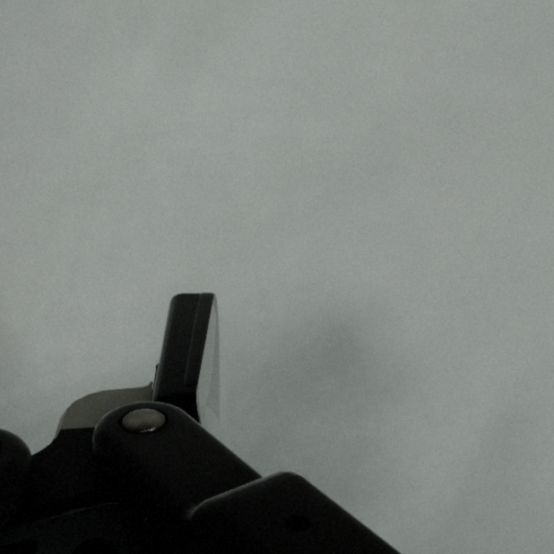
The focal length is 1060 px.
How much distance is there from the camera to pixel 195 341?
0.474 ft

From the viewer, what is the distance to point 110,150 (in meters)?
0.233

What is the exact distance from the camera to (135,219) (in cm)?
23.2

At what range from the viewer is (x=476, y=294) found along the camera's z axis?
23.1 centimetres

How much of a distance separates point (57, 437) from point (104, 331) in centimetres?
10.3

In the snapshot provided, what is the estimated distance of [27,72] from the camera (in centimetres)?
23.5

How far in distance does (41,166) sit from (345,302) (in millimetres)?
74

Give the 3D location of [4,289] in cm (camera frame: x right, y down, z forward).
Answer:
(-6.0, 0.3, 23.2)

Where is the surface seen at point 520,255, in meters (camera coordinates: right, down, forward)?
(0.052, -0.005, 0.232)

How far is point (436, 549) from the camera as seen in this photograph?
0.748ft

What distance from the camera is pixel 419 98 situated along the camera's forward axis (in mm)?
234

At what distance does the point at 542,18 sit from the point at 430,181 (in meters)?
0.043

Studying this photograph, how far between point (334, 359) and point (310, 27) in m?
0.073

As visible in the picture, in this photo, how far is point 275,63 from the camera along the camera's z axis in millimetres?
234

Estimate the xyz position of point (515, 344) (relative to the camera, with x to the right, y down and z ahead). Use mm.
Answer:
(51, 14, 231)

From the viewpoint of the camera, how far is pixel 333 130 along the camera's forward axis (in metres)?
0.233

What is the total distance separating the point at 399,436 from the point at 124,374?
2.40 inches

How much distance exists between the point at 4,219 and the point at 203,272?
0.046 m
